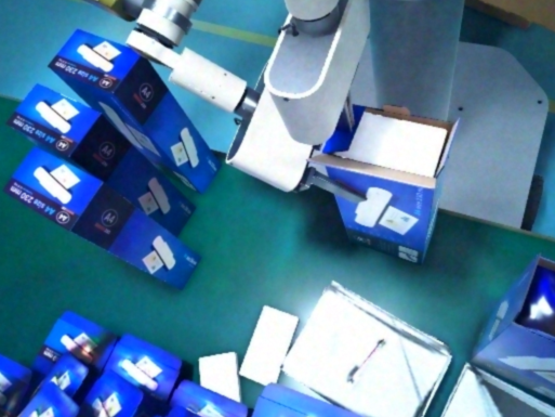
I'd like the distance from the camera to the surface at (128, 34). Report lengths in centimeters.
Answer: 213.8 centimeters
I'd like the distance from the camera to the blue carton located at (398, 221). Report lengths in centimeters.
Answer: 69.7 centimeters
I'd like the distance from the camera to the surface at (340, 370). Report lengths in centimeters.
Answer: 77.8 centimeters
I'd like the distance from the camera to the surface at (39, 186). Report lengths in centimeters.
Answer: 64.6 centimeters
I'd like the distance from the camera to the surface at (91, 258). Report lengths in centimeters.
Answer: 100.9 centimeters
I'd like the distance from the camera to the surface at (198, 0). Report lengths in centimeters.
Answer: 54.9 centimeters
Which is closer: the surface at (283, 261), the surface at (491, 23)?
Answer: the surface at (283, 261)
